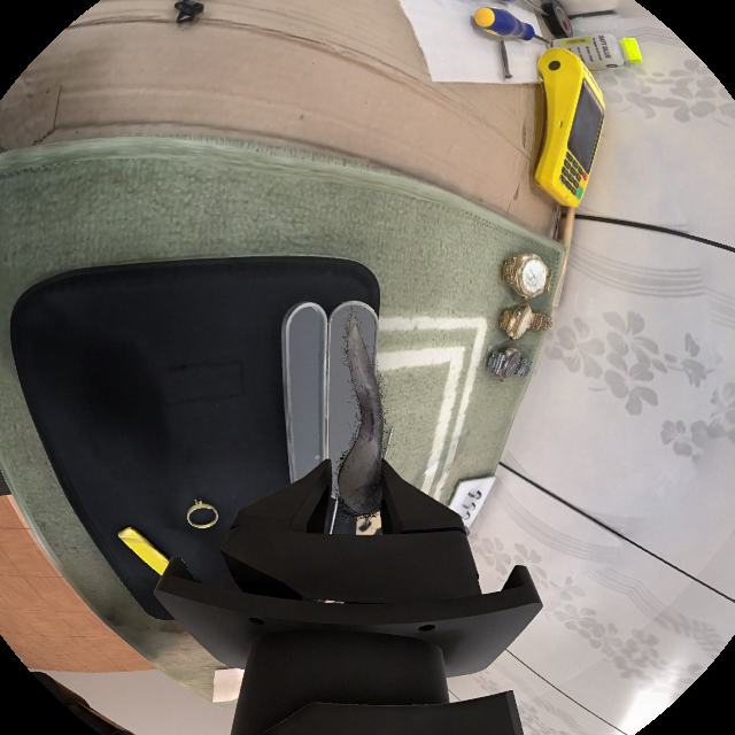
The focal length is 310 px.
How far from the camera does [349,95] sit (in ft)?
0.43

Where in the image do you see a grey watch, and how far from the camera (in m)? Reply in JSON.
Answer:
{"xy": [505, 368], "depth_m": 0.290}

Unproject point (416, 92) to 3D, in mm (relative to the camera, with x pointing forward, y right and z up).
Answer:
(144, 31, 176)

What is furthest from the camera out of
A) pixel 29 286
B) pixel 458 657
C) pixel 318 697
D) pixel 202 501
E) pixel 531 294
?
pixel 531 294

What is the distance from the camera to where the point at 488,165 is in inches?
8.13

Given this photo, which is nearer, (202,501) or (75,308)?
(75,308)

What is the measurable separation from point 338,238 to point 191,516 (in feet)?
0.67

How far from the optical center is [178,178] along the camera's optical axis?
4.45 inches

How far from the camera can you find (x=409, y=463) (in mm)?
287

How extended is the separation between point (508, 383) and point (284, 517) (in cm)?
31.2

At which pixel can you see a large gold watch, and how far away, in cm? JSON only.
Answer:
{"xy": [535, 279], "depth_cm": 26.5}

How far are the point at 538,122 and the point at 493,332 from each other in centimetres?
23.2

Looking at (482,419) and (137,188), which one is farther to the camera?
(482,419)

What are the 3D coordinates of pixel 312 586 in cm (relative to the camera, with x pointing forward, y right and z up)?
(6.5, -1.4, -5.5)

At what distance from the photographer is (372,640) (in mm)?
52

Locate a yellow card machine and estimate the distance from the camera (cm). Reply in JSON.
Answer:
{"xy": [566, 172], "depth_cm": 20.8}

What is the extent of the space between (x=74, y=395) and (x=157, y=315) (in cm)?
6.6

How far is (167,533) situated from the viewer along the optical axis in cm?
16.6

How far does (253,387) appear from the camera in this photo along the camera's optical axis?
170 mm

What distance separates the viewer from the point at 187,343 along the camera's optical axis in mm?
142
